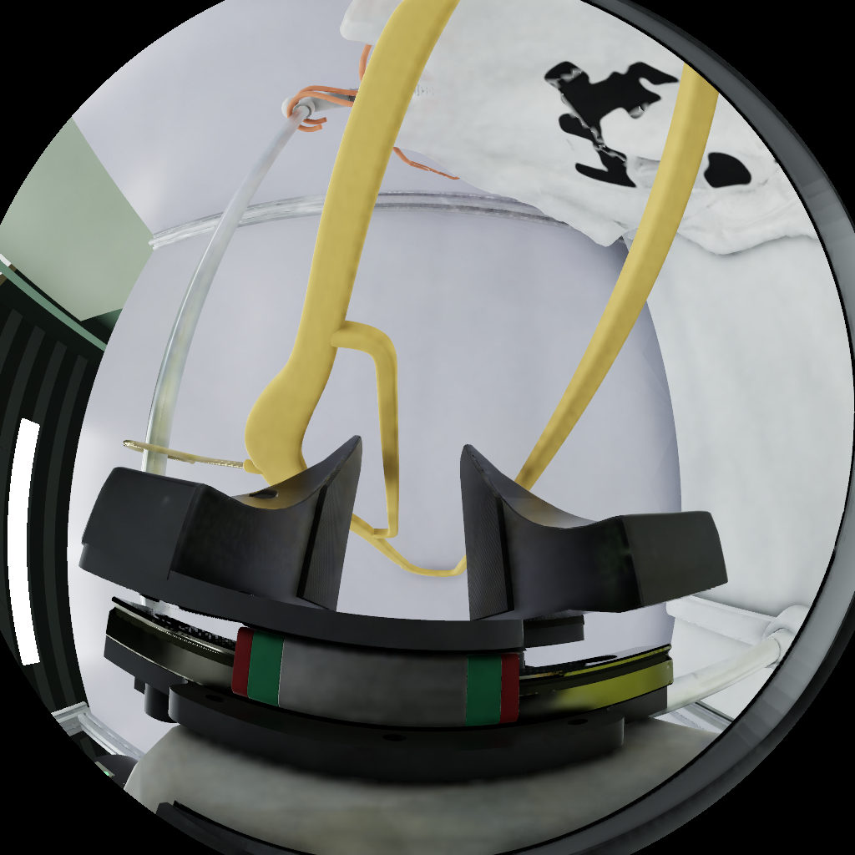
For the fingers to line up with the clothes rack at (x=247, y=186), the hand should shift 14.4 cm left.
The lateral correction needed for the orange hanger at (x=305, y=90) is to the left.
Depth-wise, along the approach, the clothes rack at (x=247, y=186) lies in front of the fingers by 17.6 cm.
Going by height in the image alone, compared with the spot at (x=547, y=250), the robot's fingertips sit lower.
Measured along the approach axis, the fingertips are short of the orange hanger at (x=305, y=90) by 32.4 cm.
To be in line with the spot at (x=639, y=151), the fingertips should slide 20.8 cm right.
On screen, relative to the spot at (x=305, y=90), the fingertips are lower.
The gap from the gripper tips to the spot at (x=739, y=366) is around 34.2 cm.
